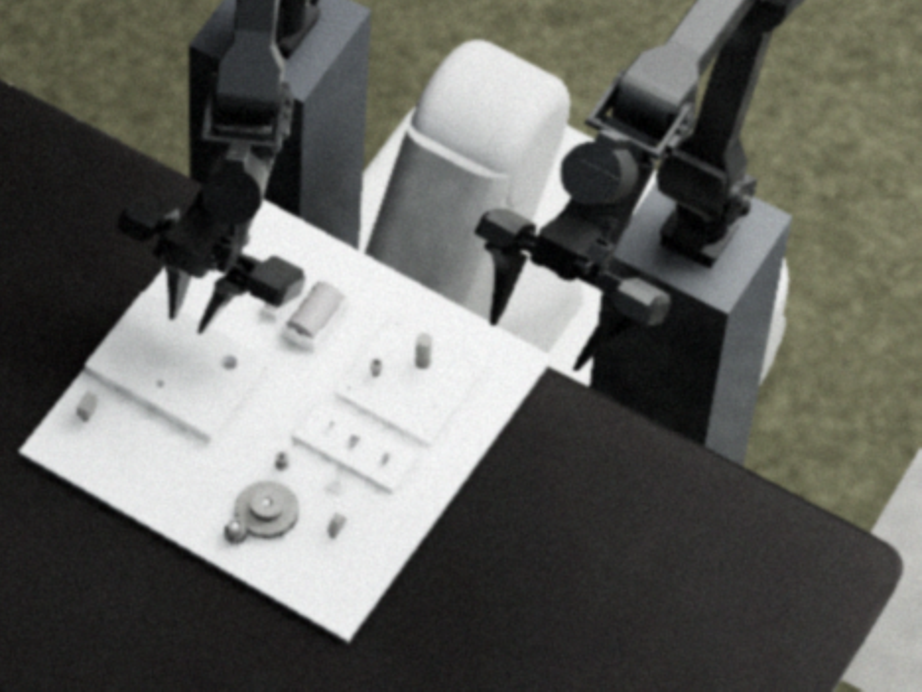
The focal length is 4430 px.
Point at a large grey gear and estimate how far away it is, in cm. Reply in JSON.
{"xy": [257, 527], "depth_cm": 430.1}
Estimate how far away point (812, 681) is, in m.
4.236
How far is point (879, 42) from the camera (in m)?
5.629
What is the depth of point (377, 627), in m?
4.261
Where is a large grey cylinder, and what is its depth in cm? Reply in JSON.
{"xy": [314, 306], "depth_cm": 441.6}
